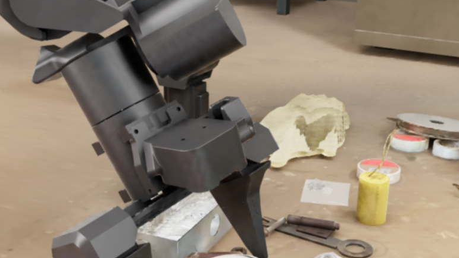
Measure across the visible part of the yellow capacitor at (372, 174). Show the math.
Physical span ≈ 3.3 cm
Edges: (361, 173), (389, 177)
Span in the image = √((389 - 361)² + (177 - 173)²) = 28 px
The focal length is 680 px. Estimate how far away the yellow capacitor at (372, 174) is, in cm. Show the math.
Depth = focal length · physical span / span in the image = 680 · 3.3 / 28 = 80.1 cm
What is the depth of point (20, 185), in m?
0.883
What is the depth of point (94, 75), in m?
0.472
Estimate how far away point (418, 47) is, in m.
1.589
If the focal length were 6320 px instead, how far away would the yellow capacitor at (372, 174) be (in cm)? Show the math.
Depth = focal length · physical span / span in the image = 6320 · 3.3 / 28 = 744.9 cm
